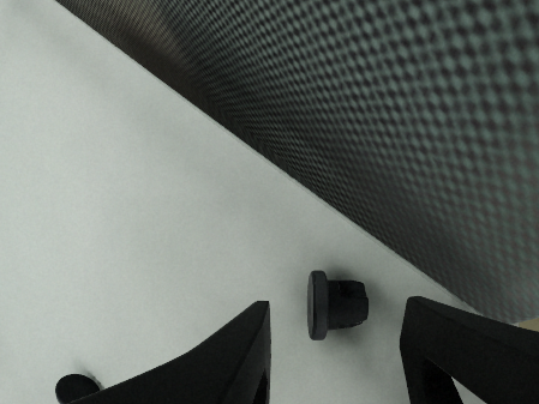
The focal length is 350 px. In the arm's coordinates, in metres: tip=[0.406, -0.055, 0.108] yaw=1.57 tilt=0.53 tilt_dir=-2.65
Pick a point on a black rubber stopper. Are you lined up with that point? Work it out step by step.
Black rubber stopper: pixel (337, 306)
Where the gripper would land: (343, 316)
Gap right in the image ≈ -0.002 m
Gap up in the image ≈ 0.002 m
Image right, in the arm's axes = (cos(yaw), sin(yaw)) = (cos(1.57), sin(1.57)) = (0.001, 1.000)
Image up, in the arm's axes = (-sin(yaw), cos(yaw)) = (-1.000, 0.001)
Move = gap right × image right + gap up × image up = -0.002 × (0.001, 1.000) + 0.002 × (-1.000, 0.001) = (-0.002, -0.002) m
New position = tip + move = (0.406, -0.055) + (-0.002, -0.002) = (0.404, -0.057) m
Distance to move = √((-0.002)² + (-0.002)²) = 0.003 m
Lined up (within 0.02 m)? 0.003 < 0.02, so yes
